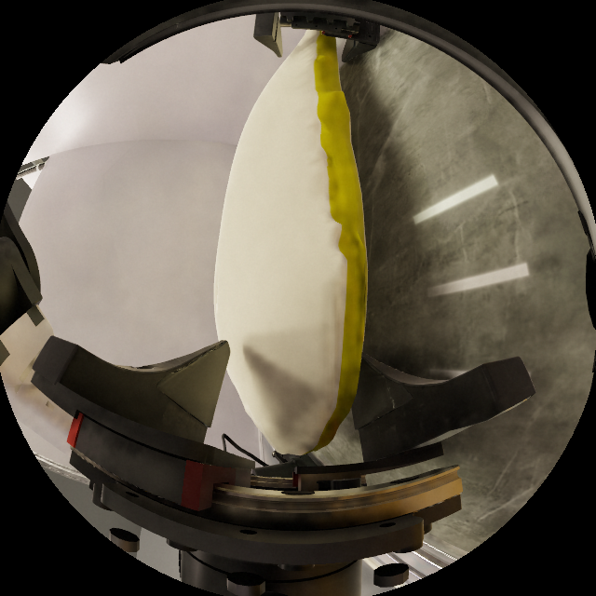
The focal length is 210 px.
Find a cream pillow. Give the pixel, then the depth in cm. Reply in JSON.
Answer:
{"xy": [313, 200], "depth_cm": 10.1}

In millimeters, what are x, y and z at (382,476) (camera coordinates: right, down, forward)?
(62, 131, 108)

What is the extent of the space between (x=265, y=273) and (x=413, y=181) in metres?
0.112

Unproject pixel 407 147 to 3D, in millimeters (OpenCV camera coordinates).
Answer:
(75, -103, 106)

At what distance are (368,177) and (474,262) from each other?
4.40 inches

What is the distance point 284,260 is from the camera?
0.369ft

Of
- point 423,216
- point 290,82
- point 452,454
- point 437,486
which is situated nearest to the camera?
point 437,486

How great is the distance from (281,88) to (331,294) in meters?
0.216

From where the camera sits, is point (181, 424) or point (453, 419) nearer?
point (453, 419)

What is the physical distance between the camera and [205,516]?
18 millimetres

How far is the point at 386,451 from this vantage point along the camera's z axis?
0.071m

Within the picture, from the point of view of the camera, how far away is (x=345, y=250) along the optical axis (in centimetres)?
8.9

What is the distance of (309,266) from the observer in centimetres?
9.8

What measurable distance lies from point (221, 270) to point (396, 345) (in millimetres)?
167

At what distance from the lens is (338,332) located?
83mm

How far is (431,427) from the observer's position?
46 millimetres

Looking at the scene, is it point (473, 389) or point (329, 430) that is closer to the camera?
point (473, 389)

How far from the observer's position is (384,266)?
135 millimetres
